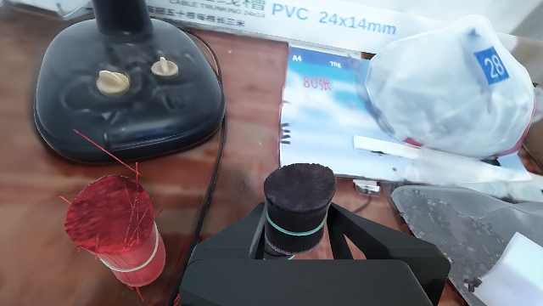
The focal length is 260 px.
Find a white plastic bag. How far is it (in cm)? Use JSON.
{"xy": [458, 67], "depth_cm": 35.5}
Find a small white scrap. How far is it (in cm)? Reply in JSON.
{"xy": [377, 193], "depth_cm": 31.3}
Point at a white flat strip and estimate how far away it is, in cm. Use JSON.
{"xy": [369, 144], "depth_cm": 35.5}
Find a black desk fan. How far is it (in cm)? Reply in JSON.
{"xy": [128, 69], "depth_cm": 29.3}
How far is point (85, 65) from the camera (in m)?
0.288
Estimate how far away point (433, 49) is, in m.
0.395
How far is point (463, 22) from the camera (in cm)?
39.1
